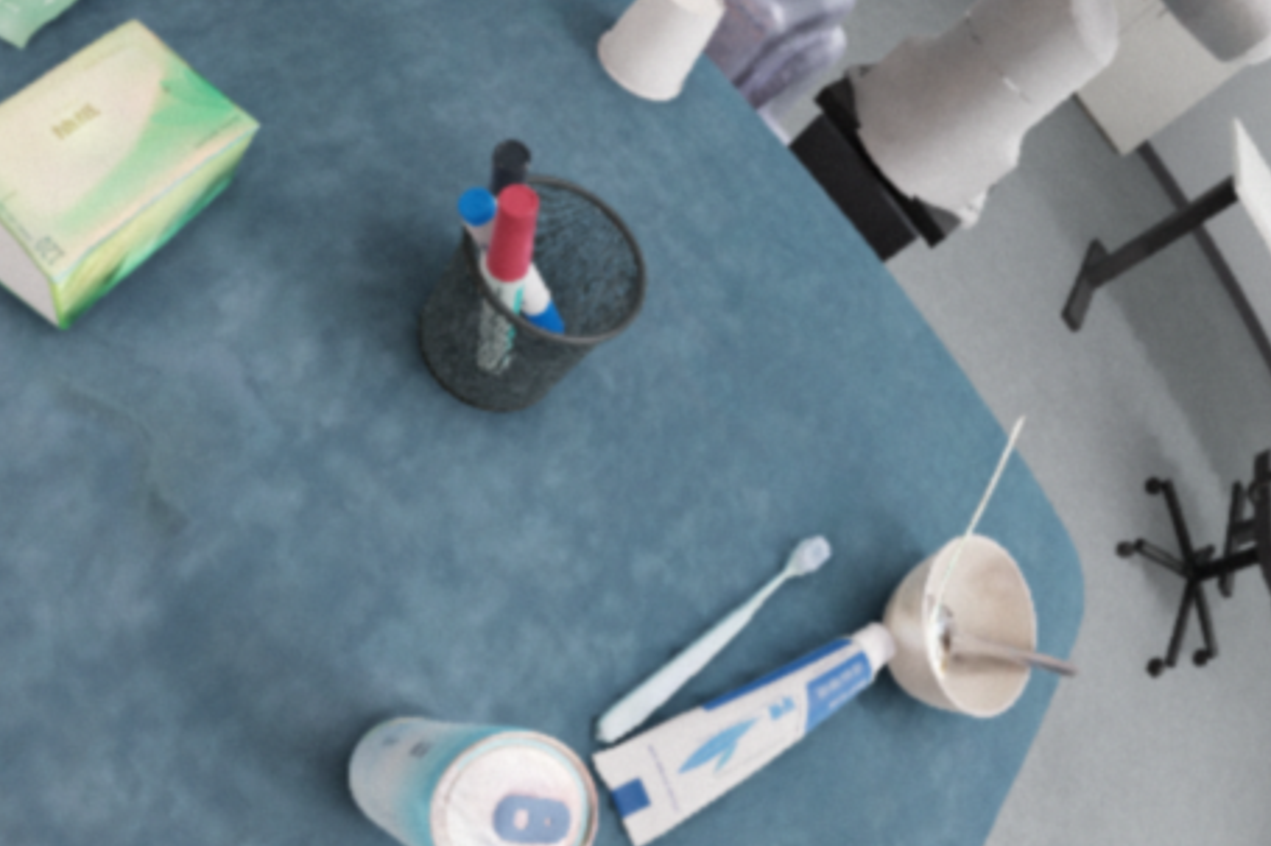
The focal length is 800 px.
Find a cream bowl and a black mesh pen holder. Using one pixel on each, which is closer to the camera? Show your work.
Cream bowl: pixel (984, 682), depth ≈ 44.0 cm
Black mesh pen holder: pixel (467, 286), depth ≈ 35.2 cm
Comparison: 35.2 < 44.0
Answer: black mesh pen holder
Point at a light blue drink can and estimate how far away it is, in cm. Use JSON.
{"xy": [428, 797], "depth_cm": 20.8}
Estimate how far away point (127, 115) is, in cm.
33.3
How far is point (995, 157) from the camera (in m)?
0.59
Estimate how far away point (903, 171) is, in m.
0.63
